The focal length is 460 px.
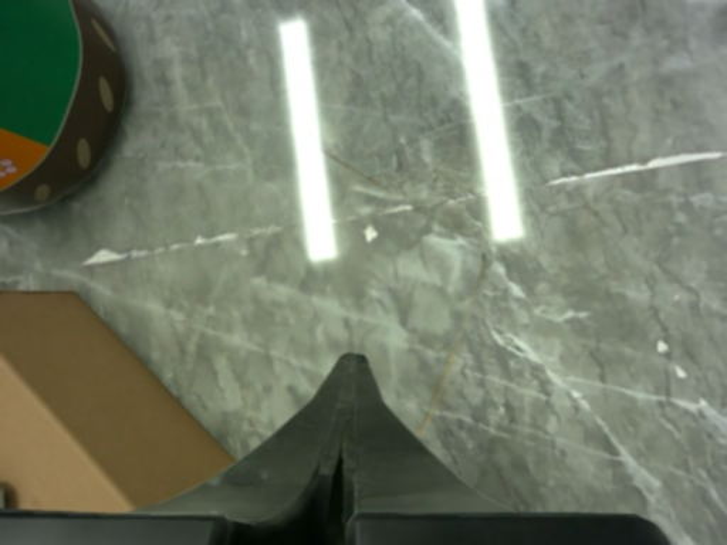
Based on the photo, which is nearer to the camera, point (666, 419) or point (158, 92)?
point (666, 419)

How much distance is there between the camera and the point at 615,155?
0.181 metres

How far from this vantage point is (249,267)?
0.217 meters

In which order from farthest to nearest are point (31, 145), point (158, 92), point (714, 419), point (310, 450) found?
1. point (158, 92)
2. point (31, 145)
3. point (714, 419)
4. point (310, 450)

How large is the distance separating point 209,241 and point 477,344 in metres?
0.133

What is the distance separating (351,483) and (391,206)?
0.146m

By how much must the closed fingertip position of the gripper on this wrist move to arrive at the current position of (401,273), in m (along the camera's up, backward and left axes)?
(0.020, -0.063, -0.019)

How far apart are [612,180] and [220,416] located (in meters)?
0.197

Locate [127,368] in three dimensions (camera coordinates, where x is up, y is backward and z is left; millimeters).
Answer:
(-44, -212, 109)

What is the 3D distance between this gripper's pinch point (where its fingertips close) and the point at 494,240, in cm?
8.5

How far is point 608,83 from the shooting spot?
18.3 cm

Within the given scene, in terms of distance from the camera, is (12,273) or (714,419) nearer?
(714,419)

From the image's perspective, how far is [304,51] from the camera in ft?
0.708

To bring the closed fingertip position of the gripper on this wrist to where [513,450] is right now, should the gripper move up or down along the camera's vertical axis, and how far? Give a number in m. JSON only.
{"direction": "down", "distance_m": 0.051}

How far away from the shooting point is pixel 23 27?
0.603ft

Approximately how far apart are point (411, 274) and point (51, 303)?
168 mm

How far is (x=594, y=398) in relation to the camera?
17.8cm

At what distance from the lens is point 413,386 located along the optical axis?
0.640 ft

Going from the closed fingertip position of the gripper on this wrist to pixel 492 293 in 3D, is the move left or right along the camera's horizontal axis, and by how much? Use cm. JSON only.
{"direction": "right", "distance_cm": 5.6}

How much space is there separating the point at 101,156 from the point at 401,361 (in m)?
0.181

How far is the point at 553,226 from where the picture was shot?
18.5cm

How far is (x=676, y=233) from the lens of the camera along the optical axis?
17.5cm

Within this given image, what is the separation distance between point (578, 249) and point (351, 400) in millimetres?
125

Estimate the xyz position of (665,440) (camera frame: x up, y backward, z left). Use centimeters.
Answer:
(-6.3, -17.2, -11.2)

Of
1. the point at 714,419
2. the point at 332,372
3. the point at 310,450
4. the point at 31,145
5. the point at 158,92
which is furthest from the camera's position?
the point at 158,92

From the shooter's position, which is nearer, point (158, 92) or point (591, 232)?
point (591, 232)

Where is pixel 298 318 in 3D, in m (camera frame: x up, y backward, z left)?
(-0.021, -0.209, 0.029)
